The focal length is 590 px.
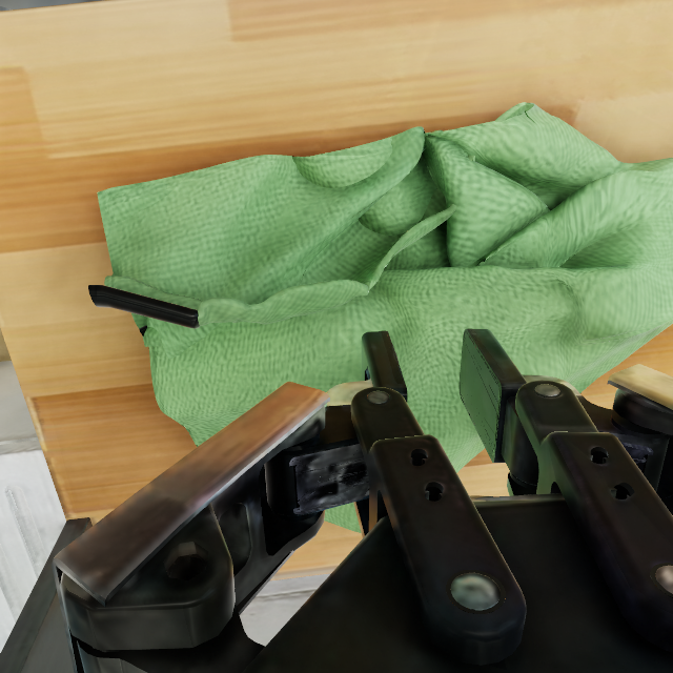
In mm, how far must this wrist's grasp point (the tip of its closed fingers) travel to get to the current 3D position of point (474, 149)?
73

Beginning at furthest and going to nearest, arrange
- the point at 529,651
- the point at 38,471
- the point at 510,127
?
the point at 38,471 > the point at 510,127 > the point at 529,651

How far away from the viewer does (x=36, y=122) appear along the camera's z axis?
0.20 metres

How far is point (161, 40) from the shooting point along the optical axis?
19.4 centimetres

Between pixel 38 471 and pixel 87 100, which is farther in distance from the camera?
pixel 38 471

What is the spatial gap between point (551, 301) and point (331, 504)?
0.374 ft

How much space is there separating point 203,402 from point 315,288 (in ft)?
0.23

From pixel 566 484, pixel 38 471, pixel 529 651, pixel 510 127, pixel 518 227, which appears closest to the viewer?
pixel 529 651

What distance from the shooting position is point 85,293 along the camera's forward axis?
225 mm

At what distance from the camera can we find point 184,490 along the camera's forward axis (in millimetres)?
89

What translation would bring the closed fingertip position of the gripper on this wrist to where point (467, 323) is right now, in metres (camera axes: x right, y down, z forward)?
(0.019, -0.012, 0.029)

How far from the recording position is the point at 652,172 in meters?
0.20

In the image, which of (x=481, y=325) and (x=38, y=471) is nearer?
(x=481, y=325)

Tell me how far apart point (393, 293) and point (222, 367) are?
0.07m

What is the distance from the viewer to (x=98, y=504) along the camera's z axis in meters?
0.26

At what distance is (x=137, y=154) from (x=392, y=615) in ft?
0.60

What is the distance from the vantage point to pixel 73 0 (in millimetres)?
211

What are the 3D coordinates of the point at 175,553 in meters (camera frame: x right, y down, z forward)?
(-0.022, 0.030, 0.081)

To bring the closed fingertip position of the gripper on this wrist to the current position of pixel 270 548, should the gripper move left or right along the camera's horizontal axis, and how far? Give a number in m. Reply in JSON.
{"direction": "left", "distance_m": 0.039}

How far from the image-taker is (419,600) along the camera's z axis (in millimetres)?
75

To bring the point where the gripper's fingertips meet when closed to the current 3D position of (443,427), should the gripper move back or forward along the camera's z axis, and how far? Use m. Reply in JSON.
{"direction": "forward", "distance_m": 0.047}

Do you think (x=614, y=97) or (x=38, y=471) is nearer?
(x=614, y=97)

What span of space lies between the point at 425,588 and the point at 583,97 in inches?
7.67

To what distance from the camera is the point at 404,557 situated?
82 mm

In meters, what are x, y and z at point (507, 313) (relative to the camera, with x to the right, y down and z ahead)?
(0.058, -0.008, 0.198)

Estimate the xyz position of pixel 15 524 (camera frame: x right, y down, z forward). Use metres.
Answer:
(-0.145, 0.085, 0.265)

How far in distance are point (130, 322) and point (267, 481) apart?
133 millimetres
